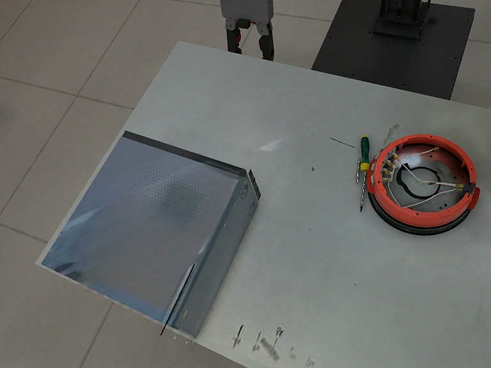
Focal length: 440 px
Find the true width of the grey case at (191,227). [millimeters]
379
Please report the distance between the lens and the grey case at (191,227). [millimeters]
951
